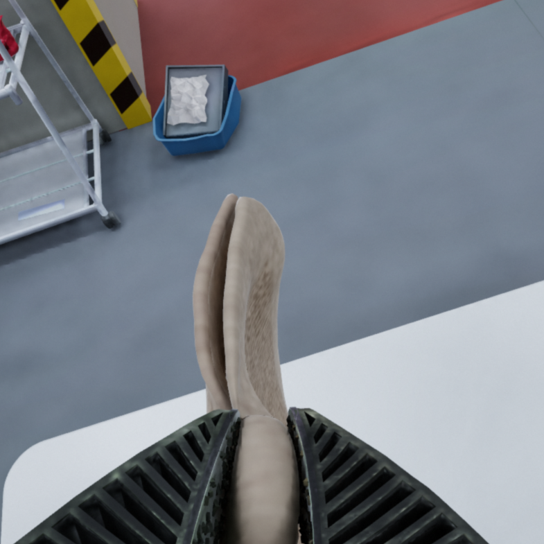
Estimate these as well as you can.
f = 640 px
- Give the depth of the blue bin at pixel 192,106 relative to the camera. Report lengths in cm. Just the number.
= 197.9
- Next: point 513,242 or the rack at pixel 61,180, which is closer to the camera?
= point 513,242
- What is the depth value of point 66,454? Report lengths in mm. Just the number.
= 574
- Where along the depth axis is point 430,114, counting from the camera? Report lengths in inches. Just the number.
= 72.0
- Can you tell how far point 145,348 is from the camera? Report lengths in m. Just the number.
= 1.615
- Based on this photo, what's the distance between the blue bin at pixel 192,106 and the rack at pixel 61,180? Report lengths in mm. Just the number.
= 456
